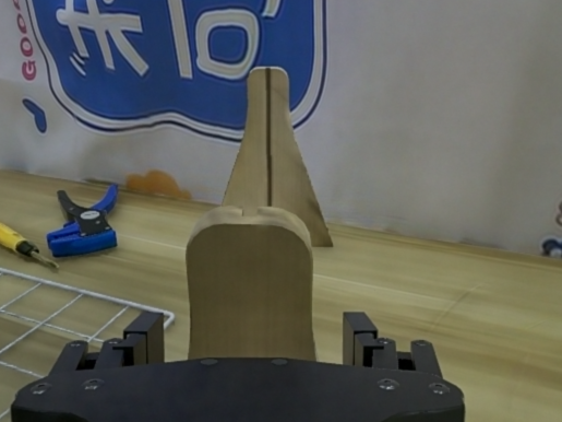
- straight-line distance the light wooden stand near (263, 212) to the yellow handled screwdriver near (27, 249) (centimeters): 43.7
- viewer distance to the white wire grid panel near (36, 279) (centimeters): 47.1
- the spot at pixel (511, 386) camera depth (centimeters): 35.3
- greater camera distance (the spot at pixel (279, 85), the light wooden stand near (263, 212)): spot at pixel (279, 85)
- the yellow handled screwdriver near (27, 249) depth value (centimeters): 51.0
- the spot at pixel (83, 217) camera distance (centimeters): 56.1
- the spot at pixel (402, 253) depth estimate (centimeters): 53.5
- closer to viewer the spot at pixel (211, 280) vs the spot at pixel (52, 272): spot at pixel (211, 280)
